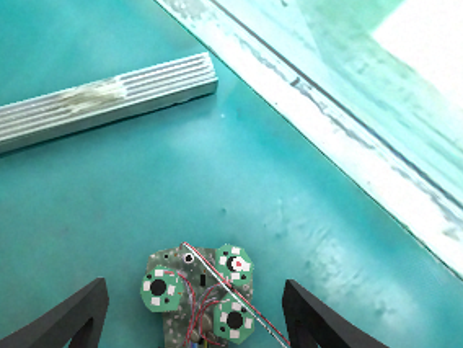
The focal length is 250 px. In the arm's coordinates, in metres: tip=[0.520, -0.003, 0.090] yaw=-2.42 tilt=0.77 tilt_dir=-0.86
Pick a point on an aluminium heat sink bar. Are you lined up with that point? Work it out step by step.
Aluminium heat sink bar: pixel (189, 75)
Spot straight below the gripper: (196, 287)
Offset right in the image ≈ -0.007 m
Offset up in the image ≈ 0.126 m
Image right, in the arm's axes = (cos(yaw), sin(yaw)) = (cos(-2.42), sin(-2.42)) = (-0.751, -0.661)
Image up, in the arm's axes = (-sin(yaw), cos(yaw)) = (0.661, -0.751)
Move = offset right × image right + offset up × image up = -0.007 × (-0.751, -0.661) + 0.126 × (0.661, -0.751) = (0.089, -0.090) m
Goal = tip + move = (0.520, -0.003) + (0.089, -0.090) = (0.609, -0.093) m
Distance to move = √(0.089² + (-0.090)²) = 0.127 m
Lined up (within 0.02 m)? 0.127 ≥ 0.02, so no
